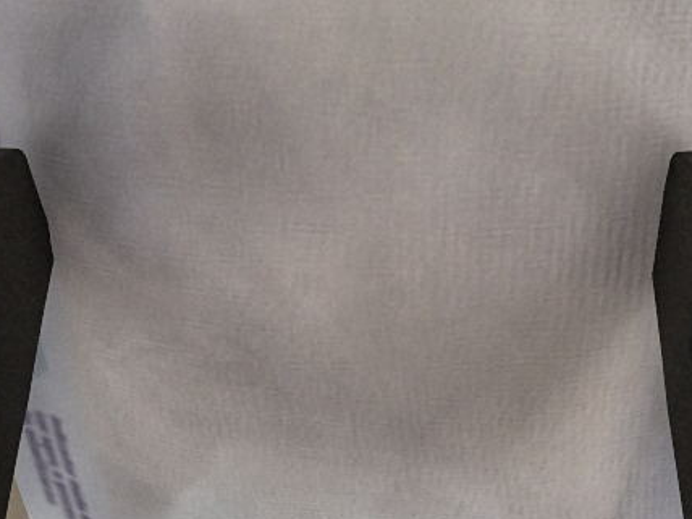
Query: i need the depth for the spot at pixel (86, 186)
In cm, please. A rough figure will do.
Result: 8 centimeters.
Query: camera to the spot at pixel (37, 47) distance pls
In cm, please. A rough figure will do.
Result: The depth is 8 centimeters.
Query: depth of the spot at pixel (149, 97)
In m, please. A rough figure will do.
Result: I'd say 0.08 meters.
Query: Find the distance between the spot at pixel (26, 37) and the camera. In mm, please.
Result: I'd estimate 79 millimeters.
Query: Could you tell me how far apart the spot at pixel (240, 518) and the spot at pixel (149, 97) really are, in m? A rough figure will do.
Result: Best guess: 0.05 meters.
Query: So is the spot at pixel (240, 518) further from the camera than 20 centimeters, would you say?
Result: No.
